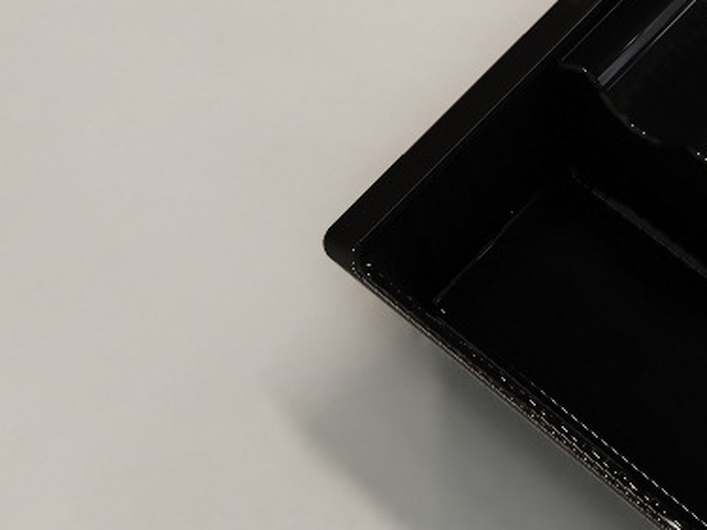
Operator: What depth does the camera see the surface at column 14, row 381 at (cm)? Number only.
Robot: 41.1
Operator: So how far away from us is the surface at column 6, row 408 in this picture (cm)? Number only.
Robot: 40.9
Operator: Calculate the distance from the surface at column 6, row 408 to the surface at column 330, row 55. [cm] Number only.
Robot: 10.2
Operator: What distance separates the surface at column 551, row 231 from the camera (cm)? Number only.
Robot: 40.6
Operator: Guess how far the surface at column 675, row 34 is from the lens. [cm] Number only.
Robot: 39.0
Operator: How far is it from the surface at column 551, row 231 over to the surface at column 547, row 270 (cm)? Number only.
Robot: 0.9
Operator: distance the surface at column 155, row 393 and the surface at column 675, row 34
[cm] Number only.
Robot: 12.7
